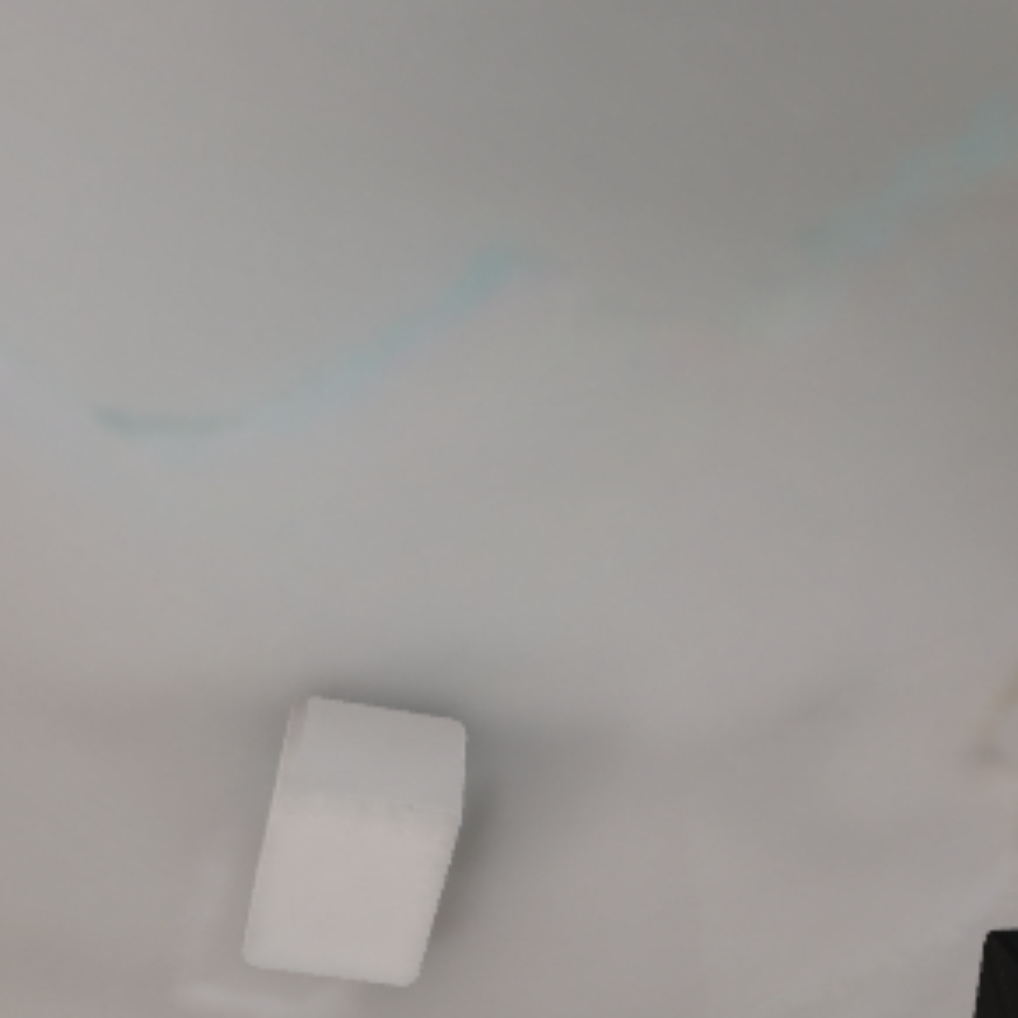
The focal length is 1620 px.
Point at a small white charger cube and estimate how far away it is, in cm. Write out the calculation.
Pixel: (397, 820)
Endpoints: (266, 827), (450, 859)
Apparent size = √((450 - 266)² + (859 - 827)²) = 187 px
Actual size ≈ 3.3 cm
Depth = focal length × actual size / apparent size = 1620 × 3.3 / 187 = 28.6 cm
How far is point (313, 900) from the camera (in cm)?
29.7
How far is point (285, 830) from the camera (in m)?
0.286
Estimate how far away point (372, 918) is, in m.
0.299
